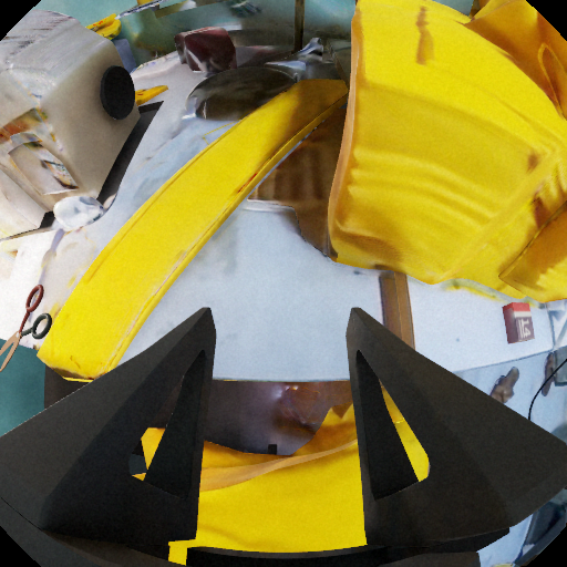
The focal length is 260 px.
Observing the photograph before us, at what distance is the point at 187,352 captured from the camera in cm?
6.3

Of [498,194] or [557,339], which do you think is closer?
[498,194]

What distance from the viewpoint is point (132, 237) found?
0.553 feet

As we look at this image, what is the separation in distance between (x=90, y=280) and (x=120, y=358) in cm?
6.6

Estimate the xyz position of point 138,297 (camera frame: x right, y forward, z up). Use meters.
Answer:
(-0.095, 0.151, -0.009)

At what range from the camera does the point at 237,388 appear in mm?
799

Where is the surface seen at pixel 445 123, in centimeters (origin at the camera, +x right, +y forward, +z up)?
(4.7, 5.4, 4.7)

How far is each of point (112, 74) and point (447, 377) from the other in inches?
12.09

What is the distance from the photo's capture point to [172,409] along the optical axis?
766mm

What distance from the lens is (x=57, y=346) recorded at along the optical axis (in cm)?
14.0

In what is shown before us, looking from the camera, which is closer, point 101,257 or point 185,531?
point 185,531

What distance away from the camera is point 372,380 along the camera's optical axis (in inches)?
2.91

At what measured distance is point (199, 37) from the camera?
8.60 inches

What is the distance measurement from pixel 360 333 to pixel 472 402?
4.2 cm

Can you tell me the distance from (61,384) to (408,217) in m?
1.31

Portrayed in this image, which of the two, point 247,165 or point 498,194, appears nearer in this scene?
point 498,194

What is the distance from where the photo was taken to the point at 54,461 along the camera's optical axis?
1.9cm
